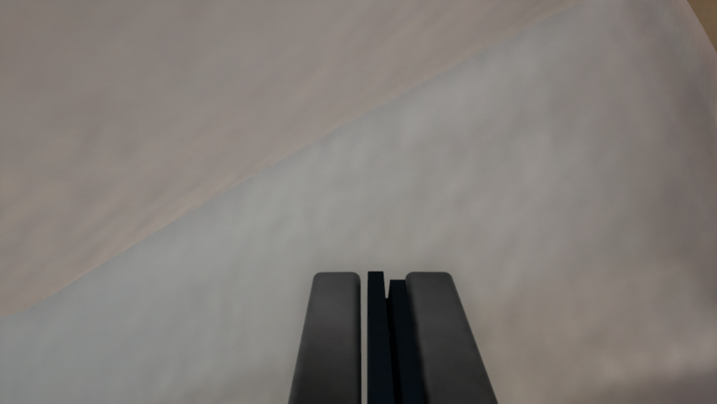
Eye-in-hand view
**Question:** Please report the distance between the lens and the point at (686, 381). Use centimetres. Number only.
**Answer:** 8.7

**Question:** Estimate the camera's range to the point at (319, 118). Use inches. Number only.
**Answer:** 2.7

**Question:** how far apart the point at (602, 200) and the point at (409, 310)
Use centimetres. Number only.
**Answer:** 3.8

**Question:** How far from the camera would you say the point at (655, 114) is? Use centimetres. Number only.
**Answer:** 9.3

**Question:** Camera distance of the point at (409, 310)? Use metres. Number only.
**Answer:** 0.072

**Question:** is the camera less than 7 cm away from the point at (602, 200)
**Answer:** no

